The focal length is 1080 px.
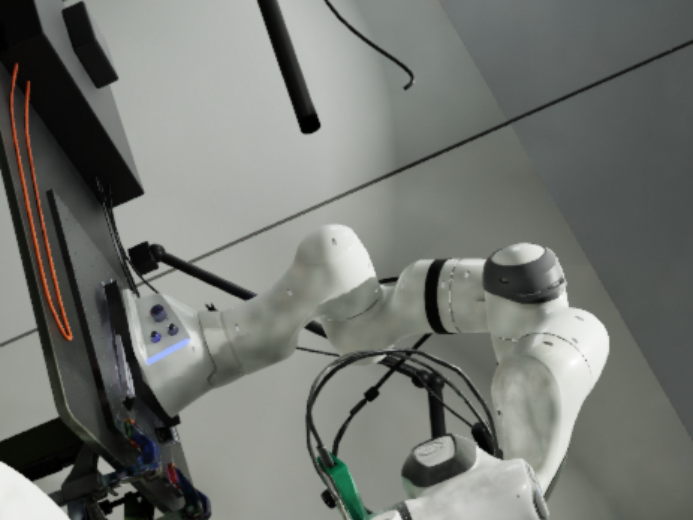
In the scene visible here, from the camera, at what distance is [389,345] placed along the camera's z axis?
1708mm

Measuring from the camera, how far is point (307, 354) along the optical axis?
9.089ft

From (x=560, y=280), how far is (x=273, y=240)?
63.47 inches

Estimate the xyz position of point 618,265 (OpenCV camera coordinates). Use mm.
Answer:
(659, 19, 2717)

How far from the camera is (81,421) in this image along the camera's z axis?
1.380 m

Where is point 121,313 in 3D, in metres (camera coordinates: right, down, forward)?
(-0.356, 0.085, 1.684)

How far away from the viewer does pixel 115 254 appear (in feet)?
6.948

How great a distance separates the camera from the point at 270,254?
9.691 ft

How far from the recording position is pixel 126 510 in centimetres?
167.4

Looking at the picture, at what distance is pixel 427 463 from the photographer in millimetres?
1127

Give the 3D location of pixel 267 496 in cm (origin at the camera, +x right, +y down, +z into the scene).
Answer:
(-19.5, 57.6, 259.1)

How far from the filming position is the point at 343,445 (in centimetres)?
262.0

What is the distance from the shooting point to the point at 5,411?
9.425ft
